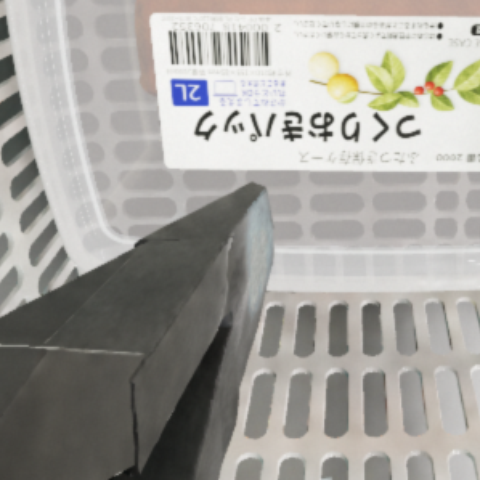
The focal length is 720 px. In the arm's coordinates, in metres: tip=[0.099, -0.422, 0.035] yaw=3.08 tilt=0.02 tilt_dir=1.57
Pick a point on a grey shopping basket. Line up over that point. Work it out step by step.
Grey shopping basket: pixel (463, 365)
Spot straight below the gripper: (351, 56)
Error right in the picture ≈ 0.050 m
Error up in the picture ≈ -0.140 m
Picture right, in the arm's axes = (cos(yaw), sin(yaw)) = (cos(3.08), sin(3.08)) = (-0.998, 0.062)
Picture up, in the arm's axes = (-sin(yaw), cos(yaw)) = (-0.062, -0.998)
Move = error right * picture right + error up * picture up = 0.050 * (-0.998, 0.062) + (-0.140) * (-0.062, -0.998) = (-0.041, 0.143) m
Target = tip + move = (0.099, -0.422) + (-0.041, 0.143) = (0.058, -0.279) m
Length of the move = sqrt((-0.041)^2 + 0.143^2) = 0.149 m
Lined up to begin with (within 0.02 m)? 0.149 >= 0.02, so no
